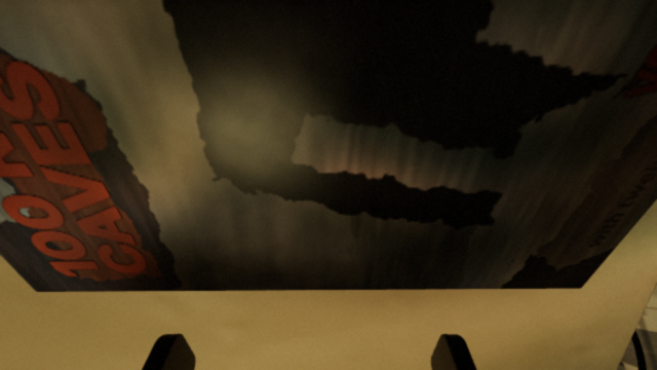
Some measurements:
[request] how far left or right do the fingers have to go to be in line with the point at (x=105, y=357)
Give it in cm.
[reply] 13.4cm to the left
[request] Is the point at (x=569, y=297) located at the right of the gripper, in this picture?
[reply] yes
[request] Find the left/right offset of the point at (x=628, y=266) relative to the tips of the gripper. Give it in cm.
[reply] 13.4cm to the right
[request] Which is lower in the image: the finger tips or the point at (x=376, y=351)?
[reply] the point at (x=376, y=351)
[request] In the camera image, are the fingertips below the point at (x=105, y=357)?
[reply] no
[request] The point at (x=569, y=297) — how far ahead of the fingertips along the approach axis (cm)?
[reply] approximately 1.7cm
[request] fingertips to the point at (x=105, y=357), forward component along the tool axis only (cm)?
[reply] approximately 2.1cm
